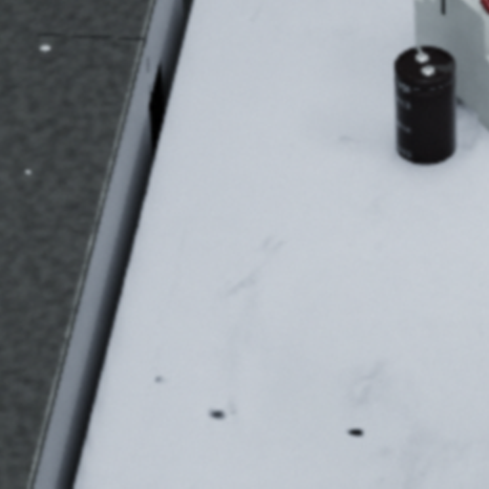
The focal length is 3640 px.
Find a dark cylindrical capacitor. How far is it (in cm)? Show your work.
Position in the image: (427, 93)
Edges: (426, 46), (426, 165)
Span in the image = 165 - 46 = 119 px
True span ≈ 5.5 cm
Distance from the camera = focal length × true span / span in the image = 3640 × 5.5 / 119 = 168.2 cm
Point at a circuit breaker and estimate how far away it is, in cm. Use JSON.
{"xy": [483, 22], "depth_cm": 166.6}
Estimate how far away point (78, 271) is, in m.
1.478
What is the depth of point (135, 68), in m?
1.586
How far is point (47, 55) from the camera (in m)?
1.594
